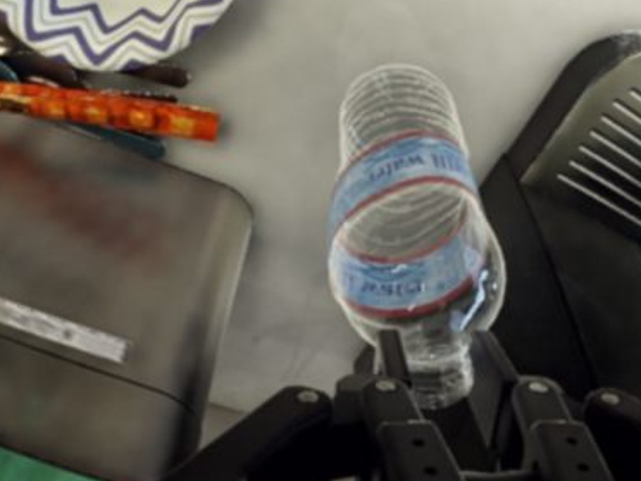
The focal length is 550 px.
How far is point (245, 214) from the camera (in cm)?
35.1
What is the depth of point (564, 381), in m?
0.212
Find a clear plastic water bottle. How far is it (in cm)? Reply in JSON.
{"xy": [407, 147], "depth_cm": 20.9}
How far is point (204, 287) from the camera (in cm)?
28.6
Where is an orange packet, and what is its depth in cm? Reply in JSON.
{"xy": [57, 102], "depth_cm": 28.0}
